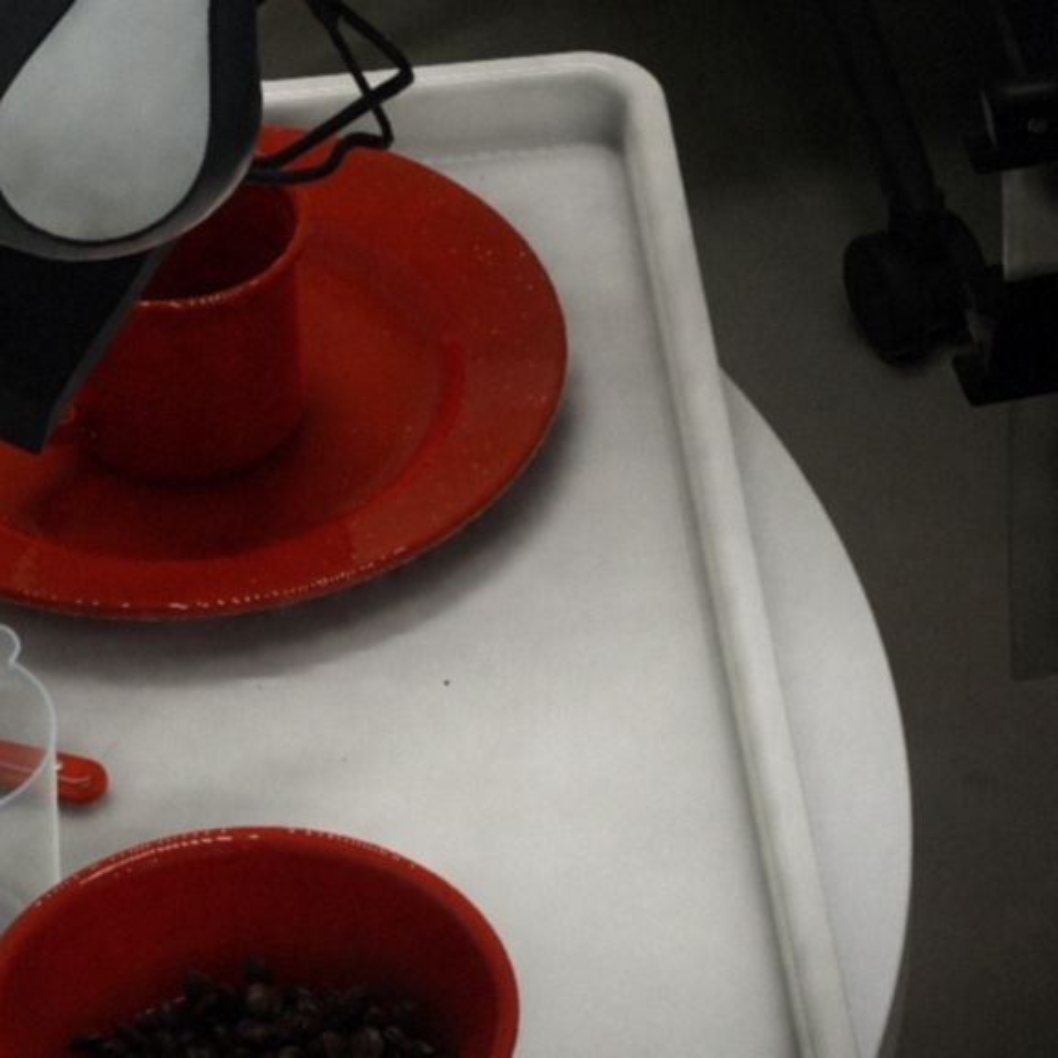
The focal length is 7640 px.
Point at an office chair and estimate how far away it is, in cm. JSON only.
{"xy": [902, 300], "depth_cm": 367.0}
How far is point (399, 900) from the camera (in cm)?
230.4
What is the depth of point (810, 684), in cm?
244.4
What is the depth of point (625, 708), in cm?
243.3
